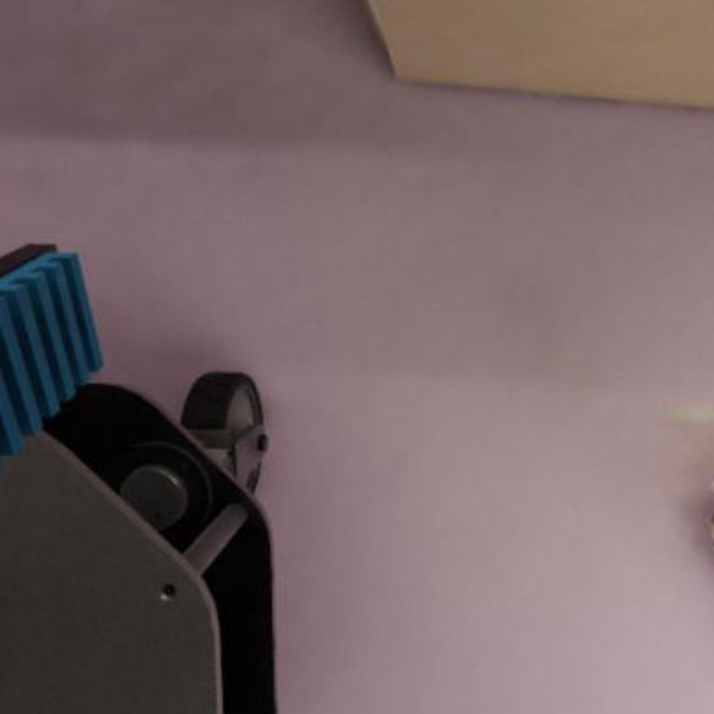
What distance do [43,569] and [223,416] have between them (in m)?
0.256

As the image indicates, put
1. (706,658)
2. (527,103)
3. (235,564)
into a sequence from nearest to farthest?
(235,564) < (527,103) < (706,658)

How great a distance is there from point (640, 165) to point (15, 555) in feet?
2.367

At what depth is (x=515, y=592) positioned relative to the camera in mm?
831

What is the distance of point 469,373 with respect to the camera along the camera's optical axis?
0.803 meters

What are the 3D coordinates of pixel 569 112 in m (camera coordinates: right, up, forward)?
(0.250, 0.285, 0.747)

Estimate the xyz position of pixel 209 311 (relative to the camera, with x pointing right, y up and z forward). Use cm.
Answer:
(-17.9, 5.5, 83.8)

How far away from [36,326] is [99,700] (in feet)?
1.573

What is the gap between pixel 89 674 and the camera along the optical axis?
1.536ft

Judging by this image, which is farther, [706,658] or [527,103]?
[706,658]

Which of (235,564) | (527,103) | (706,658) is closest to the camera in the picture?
(235,564)

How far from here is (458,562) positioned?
0.836 metres

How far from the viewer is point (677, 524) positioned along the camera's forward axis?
0.790 meters

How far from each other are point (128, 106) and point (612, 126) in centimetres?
57.2

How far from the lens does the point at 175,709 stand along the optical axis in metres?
0.463

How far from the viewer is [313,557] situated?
86.3 cm

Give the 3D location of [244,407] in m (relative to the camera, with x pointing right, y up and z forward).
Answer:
(-0.127, -0.059, 0.777)

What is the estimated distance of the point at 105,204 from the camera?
839 mm

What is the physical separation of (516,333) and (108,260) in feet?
1.672

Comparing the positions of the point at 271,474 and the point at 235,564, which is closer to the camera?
the point at 235,564

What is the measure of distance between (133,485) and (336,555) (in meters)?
0.356

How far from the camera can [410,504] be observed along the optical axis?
32.87 inches

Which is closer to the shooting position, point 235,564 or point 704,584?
point 235,564
